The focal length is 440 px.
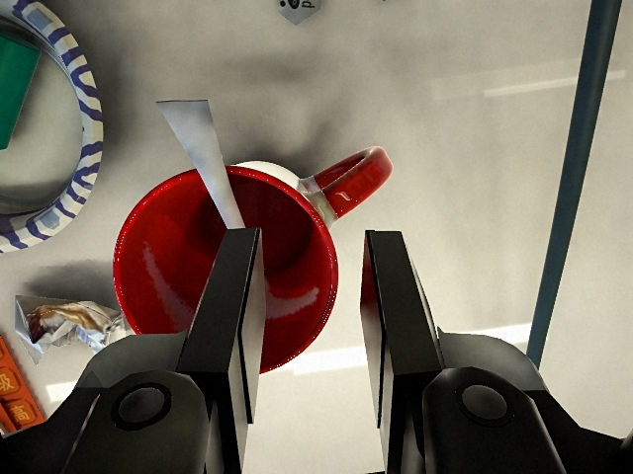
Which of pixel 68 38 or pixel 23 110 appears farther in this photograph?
pixel 23 110

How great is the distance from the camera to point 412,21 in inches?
10.10

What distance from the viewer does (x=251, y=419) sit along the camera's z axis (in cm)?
6.9

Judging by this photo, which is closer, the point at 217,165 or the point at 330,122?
the point at 217,165

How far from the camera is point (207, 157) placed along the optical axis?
142mm

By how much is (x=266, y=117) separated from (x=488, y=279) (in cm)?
18.2

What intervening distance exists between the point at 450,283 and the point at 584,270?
0.091m

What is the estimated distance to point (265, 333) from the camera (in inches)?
8.31

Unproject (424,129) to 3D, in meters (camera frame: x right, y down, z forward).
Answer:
(0.067, -0.066, 0.273)

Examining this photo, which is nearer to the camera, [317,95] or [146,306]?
[146,306]

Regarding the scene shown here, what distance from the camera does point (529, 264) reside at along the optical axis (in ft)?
0.975

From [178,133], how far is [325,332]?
8.12 inches

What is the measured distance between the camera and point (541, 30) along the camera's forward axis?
0.852ft

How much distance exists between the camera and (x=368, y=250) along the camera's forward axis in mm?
79

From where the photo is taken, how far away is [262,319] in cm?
8.6

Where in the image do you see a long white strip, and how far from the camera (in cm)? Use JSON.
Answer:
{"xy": [184, 116], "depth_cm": 12.2}

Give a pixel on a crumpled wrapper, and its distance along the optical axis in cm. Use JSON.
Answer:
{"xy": [38, 317], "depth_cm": 26.5}

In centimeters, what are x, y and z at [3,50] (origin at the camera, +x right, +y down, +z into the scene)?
(-16.1, -9.6, 22.7)

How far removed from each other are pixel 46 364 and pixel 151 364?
1.013ft
